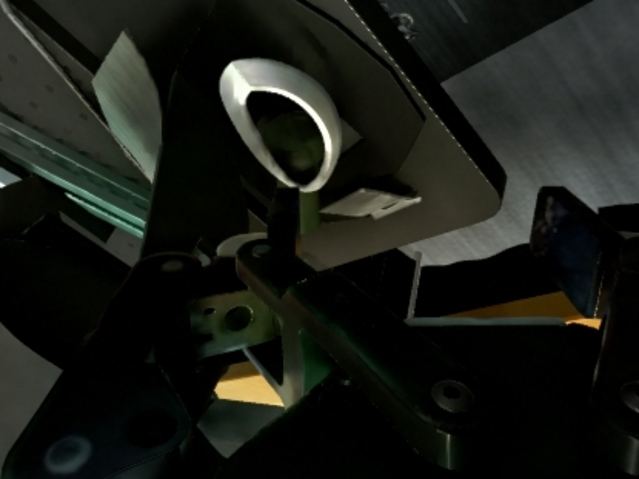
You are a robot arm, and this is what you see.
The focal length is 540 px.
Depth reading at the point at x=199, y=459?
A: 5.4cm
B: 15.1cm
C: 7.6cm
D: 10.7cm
C
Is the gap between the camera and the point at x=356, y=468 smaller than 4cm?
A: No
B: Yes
A
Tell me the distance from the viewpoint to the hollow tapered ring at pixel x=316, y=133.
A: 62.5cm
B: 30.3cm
B
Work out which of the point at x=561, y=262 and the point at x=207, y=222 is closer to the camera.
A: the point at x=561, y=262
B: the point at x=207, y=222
A
